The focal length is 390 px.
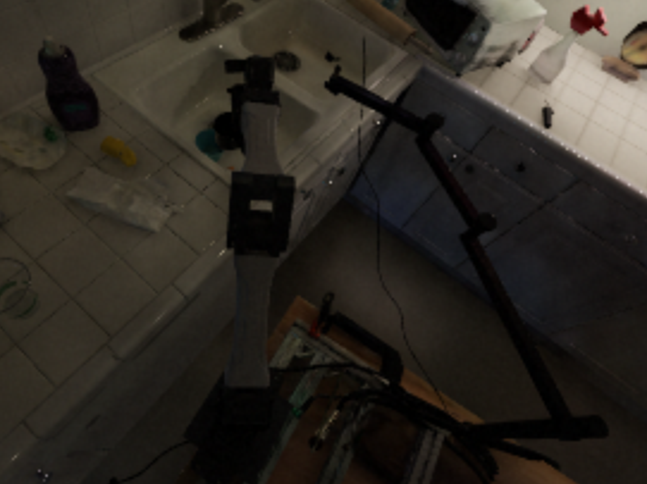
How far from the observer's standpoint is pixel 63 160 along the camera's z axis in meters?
0.808

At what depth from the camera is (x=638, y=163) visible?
130.6cm

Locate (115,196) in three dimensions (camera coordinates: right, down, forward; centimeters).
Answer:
(-46.5, -11.0, 80.2)

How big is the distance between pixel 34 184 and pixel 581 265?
1.711 meters

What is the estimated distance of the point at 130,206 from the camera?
79.7 centimetres

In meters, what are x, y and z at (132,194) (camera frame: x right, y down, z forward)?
(-0.434, -0.117, 0.815)

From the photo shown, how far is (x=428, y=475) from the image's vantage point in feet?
2.909

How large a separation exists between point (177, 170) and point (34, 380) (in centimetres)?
49.2

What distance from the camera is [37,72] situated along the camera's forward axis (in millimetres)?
812

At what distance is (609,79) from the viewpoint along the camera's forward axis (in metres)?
1.492

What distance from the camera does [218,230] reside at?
2.757 ft

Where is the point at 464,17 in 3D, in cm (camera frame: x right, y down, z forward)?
(40.1, -68.7, 116.1)

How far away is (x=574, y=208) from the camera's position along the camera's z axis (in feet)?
4.539

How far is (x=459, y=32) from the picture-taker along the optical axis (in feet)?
3.911

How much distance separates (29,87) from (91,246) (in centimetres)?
44.7
